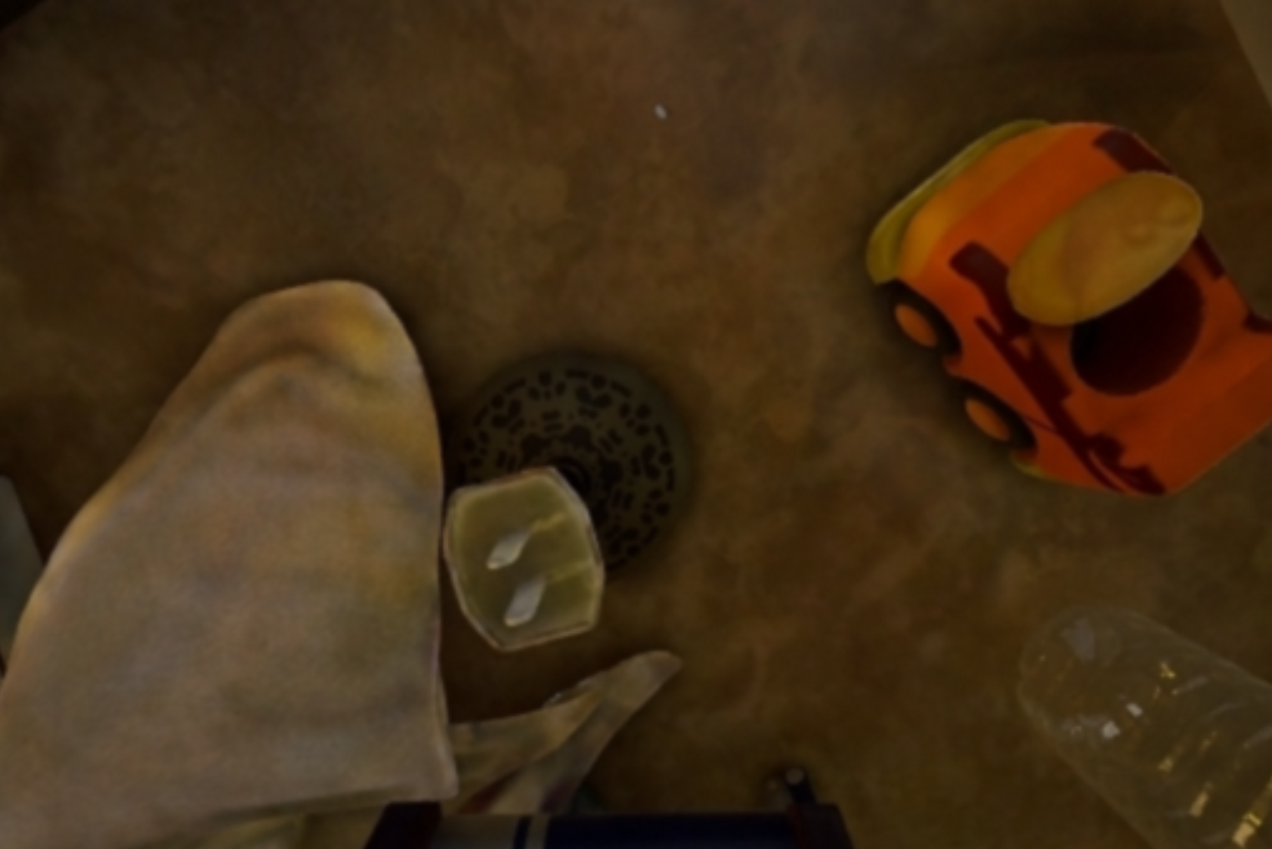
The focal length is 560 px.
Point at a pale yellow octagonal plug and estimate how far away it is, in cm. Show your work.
Pixel: (534, 589)
Opposite edges: (501, 478), (545, 640)
Apparent size = √((545 − 501)² + (640 − 478)²) = 168 px
Real size ≈ 4.0 cm
Depth = focal length × real size / apparent size = 560 × 4.0 / 168 = 13.3 cm
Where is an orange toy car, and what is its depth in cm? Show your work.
Pixel: (1032, 299)
Opposite edges: (963, 150), (1206, 468)
Apparent size = √((1206 − 963)² + (468 − 150)²) = 400 px
Real size ≈ 12.0 cm
Depth = focal length × real size / apparent size = 560 × 12.0 / 400 = 16.8 cm
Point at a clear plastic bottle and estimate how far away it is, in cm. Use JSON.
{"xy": [1115, 684], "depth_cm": 18.6}
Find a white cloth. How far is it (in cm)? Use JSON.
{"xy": [294, 672], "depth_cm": 16.9}
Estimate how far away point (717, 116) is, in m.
0.208
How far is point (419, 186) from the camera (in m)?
0.209
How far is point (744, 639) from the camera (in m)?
0.229
